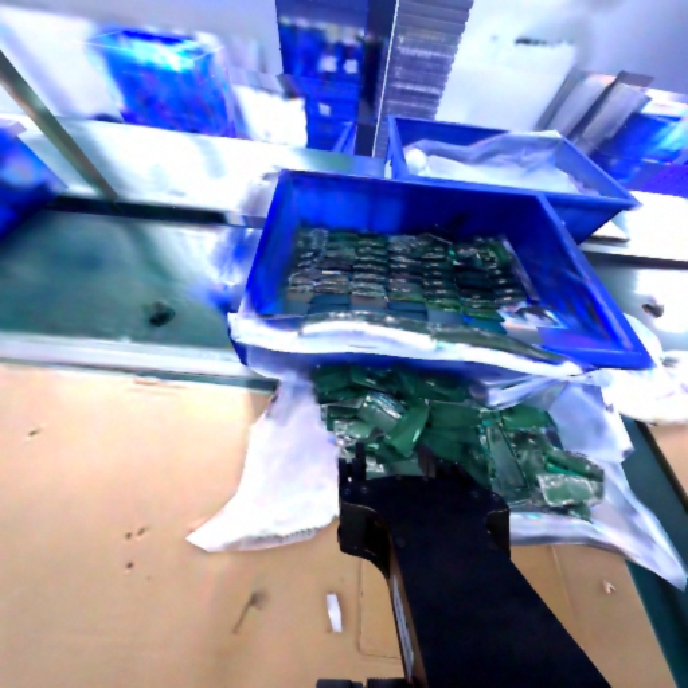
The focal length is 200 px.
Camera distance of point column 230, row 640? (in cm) 20.9 centimeters.
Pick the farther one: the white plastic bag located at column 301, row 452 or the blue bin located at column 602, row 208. The blue bin.
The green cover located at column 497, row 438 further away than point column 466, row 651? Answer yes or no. Yes.
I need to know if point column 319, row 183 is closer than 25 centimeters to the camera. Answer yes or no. No.
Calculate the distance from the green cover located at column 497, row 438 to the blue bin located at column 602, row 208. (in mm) 715 millimeters.
